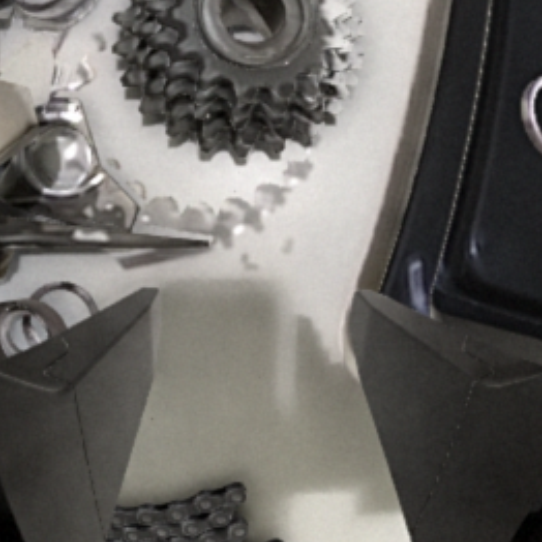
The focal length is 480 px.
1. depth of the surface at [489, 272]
180 mm
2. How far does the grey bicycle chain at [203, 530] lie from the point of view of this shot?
178 mm
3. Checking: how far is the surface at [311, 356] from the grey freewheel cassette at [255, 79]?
103 mm
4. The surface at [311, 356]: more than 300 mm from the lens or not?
no
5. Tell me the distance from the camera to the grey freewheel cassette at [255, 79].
143 mm
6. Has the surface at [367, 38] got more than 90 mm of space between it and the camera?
yes
